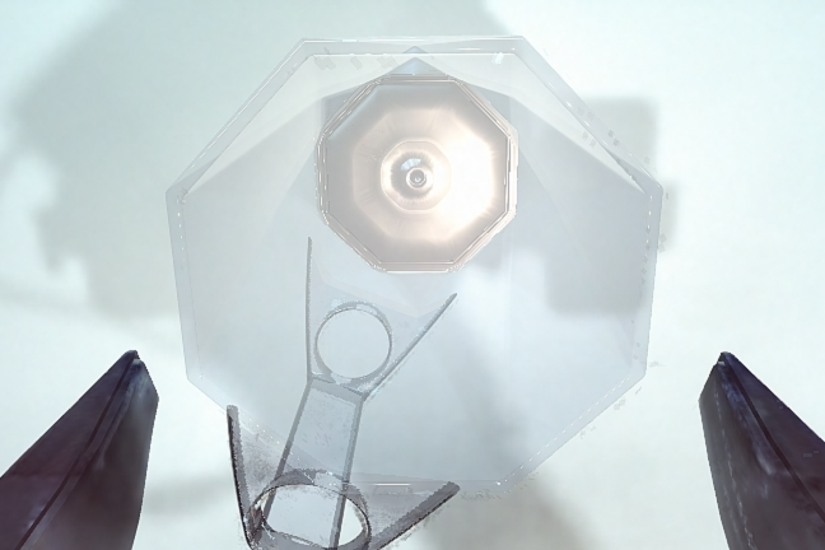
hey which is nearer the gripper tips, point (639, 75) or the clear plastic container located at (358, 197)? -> the clear plastic container located at (358, 197)
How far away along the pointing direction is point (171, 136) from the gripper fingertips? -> 11.0 centimeters
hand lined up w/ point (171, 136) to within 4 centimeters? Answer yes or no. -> no
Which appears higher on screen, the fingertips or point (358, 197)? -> point (358, 197)
